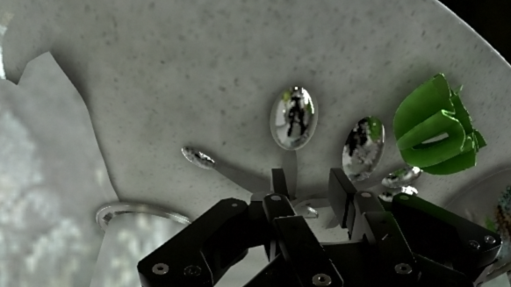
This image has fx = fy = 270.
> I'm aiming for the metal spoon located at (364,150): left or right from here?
right
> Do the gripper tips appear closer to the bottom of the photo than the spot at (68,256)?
no
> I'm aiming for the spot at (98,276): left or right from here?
left
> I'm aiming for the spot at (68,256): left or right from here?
left
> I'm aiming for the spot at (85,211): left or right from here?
left
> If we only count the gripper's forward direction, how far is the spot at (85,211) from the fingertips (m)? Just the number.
0.074
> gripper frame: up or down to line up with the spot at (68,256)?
down
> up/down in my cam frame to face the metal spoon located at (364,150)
up
